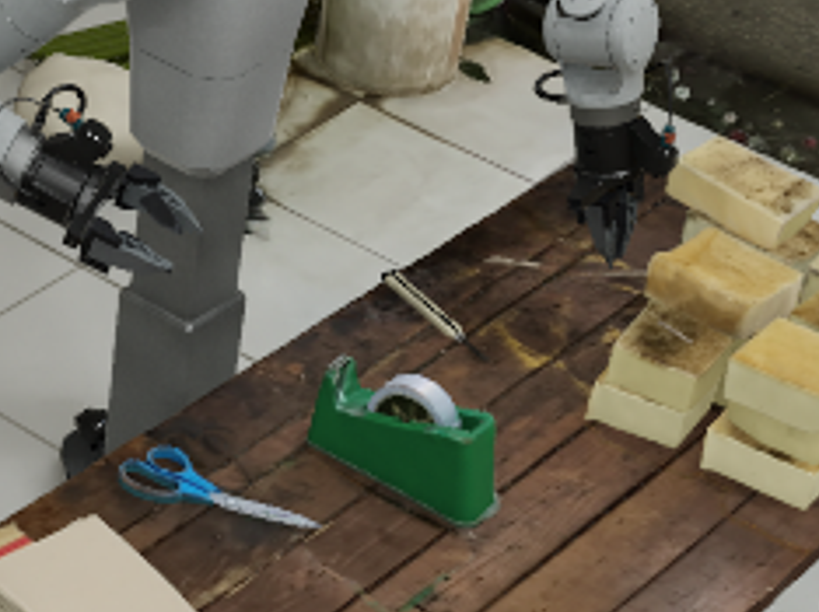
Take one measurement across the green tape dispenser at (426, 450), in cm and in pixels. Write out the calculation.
True size ~ 20.1 cm
Edges: (315, 405), (493, 478)
Apparent size = sqrt((493 - 315)**2 + (478 - 405)**2) = 192 px
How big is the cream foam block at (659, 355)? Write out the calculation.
True size ~ 11.5 cm
Edges: (620, 336), (715, 384)
Apparent size = sqrt((715 - 620)**2 + (384 - 336)**2) = 106 px
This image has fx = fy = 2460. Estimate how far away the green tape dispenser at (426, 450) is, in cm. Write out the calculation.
Depth = focal length * true size / apparent size = 2460 * 20.1 / 192 = 257.5 cm
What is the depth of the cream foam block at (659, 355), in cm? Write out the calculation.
Depth = focal length * true size / apparent size = 2460 * 11.5 / 106 = 266.9 cm
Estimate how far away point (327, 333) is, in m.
2.741
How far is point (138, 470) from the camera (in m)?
2.521
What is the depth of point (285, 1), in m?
2.685
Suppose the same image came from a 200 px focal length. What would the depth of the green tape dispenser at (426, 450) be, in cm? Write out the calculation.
Depth = focal length * true size / apparent size = 200 * 20.1 / 192 = 20.9 cm
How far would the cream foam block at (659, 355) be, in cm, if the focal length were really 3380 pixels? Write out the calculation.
Depth = focal length * true size / apparent size = 3380 * 11.5 / 106 = 366.7 cm
